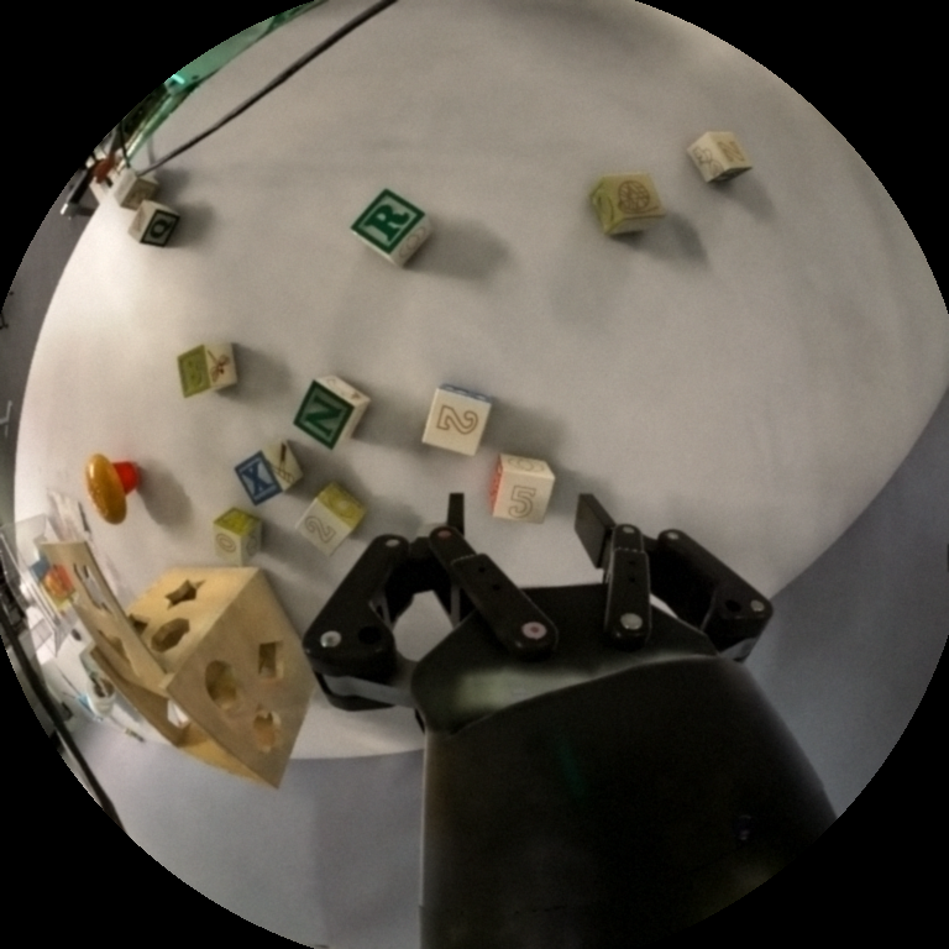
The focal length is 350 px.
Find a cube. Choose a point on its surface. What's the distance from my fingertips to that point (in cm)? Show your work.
Where the fingertips would meet: pixel (519, 508), depth ≈ 17.5 cm
Cube: pixel (510, 501), depth ≈ 19.2 cm
Ahead = object depth − fingertip depth = 19.2 − 17.5 = 1.7 cm
Right of the fingertips ≈ -0.3 cm
Down from the fingertips ≈ -0.2 cm
Straight-line distance = √(ahead² + right² + down²) = √(1.7² + (-0.3)² + (-0.2)²) = 1.7 cm
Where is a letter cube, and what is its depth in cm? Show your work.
Location: (447, 421)
Opposite edges: (430, 412), (484, 427)
Apparent span = √((484 − 430)² + (427 − 412)²) = 56 px
True span ≈ 2.9 cm
Distance = focal length × true span ÷ apparent span = 350 × 2.9 ÷ 56 = 18.1 cm
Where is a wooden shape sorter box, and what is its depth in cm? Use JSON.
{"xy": [219, 611], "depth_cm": 19.0}
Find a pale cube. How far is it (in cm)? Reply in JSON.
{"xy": [628, 208], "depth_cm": 13.4}
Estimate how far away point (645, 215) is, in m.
0.14
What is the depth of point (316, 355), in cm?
19.3
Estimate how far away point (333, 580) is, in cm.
25.1
